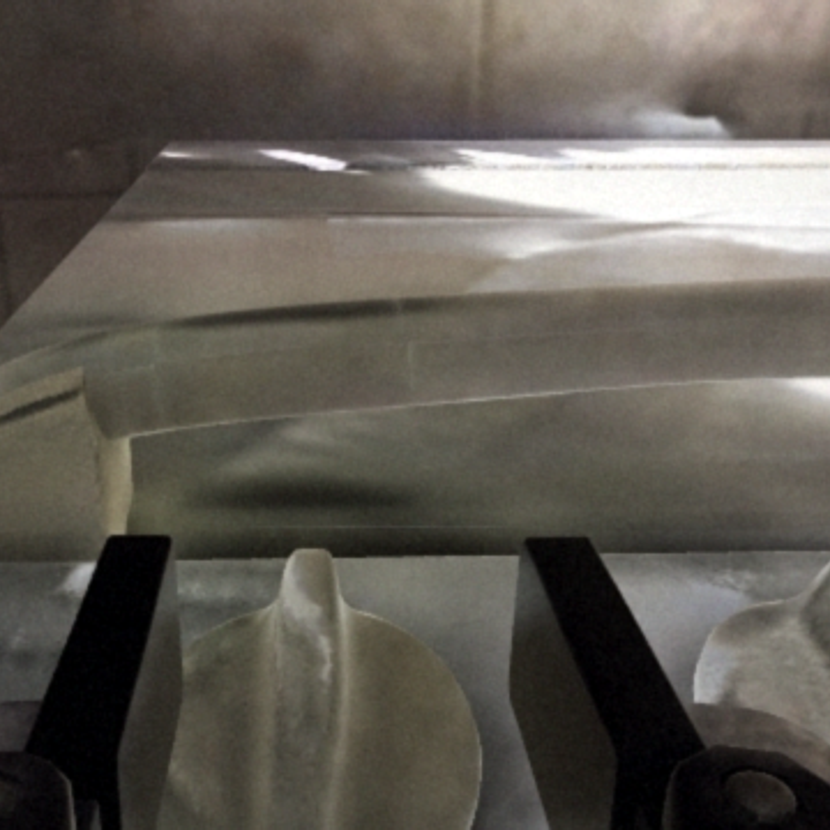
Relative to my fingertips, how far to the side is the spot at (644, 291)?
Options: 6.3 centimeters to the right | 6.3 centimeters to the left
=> 6.3 centimeters to the right
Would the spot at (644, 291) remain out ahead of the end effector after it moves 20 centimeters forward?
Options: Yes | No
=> No
